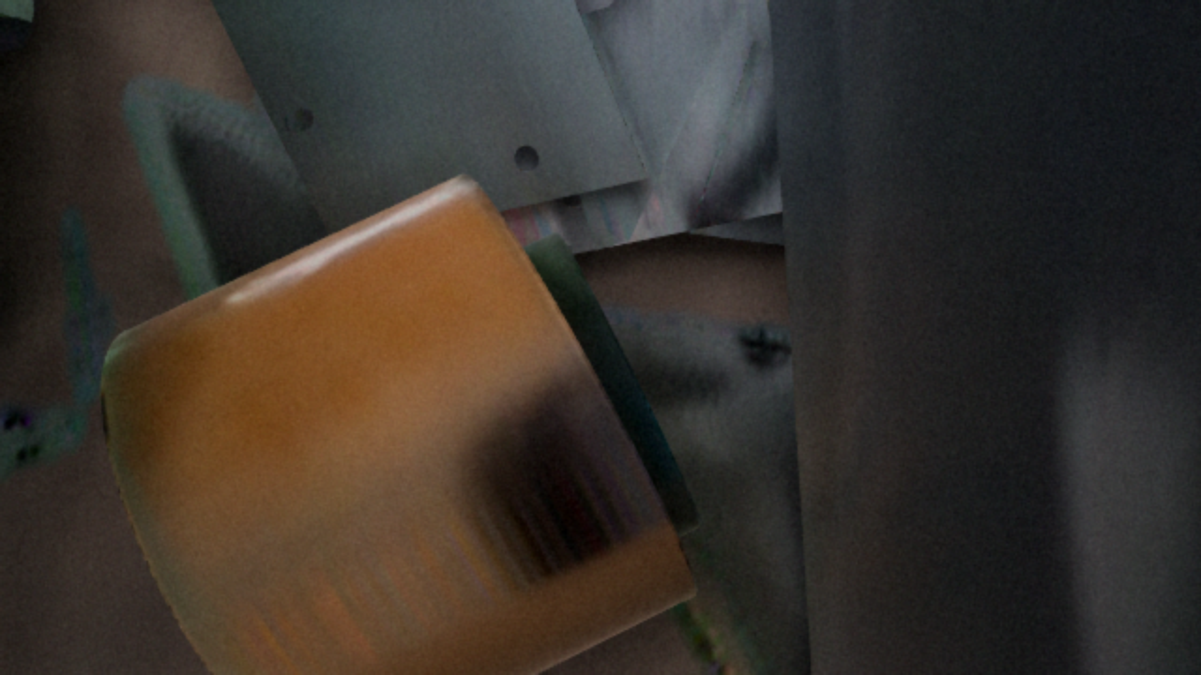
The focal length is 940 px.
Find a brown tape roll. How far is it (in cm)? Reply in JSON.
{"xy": [256, 435], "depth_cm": 10.3}
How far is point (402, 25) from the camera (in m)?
0.16
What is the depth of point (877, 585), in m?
0.09
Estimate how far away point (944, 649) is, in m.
0.07
